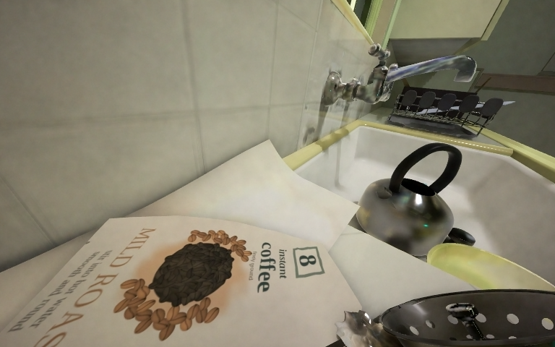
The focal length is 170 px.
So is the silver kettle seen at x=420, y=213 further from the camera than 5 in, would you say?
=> yes
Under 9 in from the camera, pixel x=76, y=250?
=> yes
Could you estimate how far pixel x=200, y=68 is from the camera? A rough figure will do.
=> It's about 6 in away.
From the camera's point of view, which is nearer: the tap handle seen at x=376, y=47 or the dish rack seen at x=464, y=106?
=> Looks like the tap handle.
